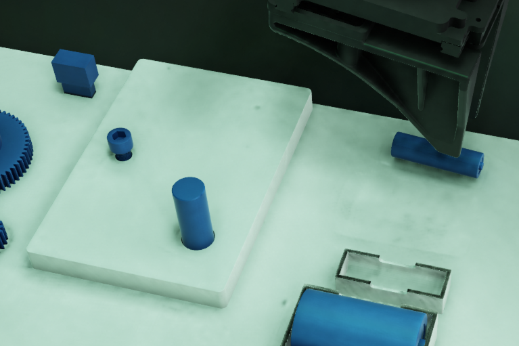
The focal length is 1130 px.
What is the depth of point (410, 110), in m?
0.573
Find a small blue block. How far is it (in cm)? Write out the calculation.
Position in the image: (82, 66)
Edges: (53, 69), (97, 77)
Apparent span = √((97 - 53)² + (77 - 69)²) = 45 px
True span ≈ 2.4 cm
Depth = focal length × true span / apparent span = 1130 × 2.4 / 45 = 60.3 cm
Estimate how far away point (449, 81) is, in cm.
54.7
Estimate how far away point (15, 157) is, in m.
0.614
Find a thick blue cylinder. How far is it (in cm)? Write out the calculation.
Position in the image: (371, 324)
Edges: (293, 318), (424, 345)
Apparent span = √((424 - 293)² + (345 - 318)²) = 134 px
True span ≈ 6.1 cm
Depth = focal length × true span / apparent span = 1130 × 6.1 / 134 = 51.4 cm
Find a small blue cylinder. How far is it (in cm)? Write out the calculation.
Position in the image: (124, 143)
Edges: (116, 128), (125, 161)
Apparent span = √((125 - 116)² + (161 - 128)²) = 34 px
True span ≈ 1.8 cm
Depth = focal length × true span / apparent span = 1130 × 1.8 / 34 = 59.8 cm
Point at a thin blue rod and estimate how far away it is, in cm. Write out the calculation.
Position in the image: (417, 154)
Edges: (392, 143), (483, 166)
Apparent span = √((483 - 392)² + (166 - 143)²) = 94 px
True span ≈ 5.1 cm
Depth = focal length × true span / apparent span = 1130 × 5.1 / 94 = 61.3 cm
